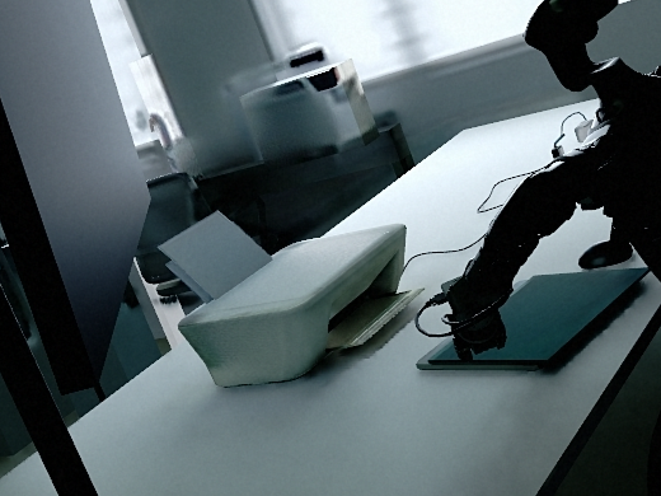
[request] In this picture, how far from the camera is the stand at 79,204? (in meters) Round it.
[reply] 0.9 metres
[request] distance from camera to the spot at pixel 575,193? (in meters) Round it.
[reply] 1.5 metres
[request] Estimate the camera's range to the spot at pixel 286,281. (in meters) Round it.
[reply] 2.3 metres
